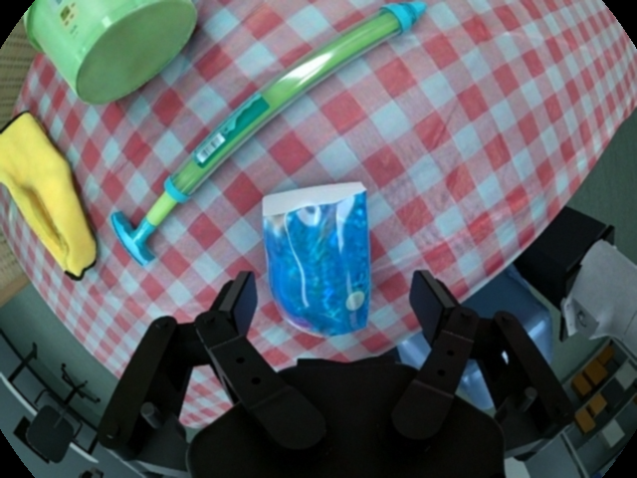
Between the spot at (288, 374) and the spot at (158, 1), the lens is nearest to the spot at (288, 374).
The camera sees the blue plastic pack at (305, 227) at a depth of 0.184 m.
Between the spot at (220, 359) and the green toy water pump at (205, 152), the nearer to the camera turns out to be the spot at (220, 359).
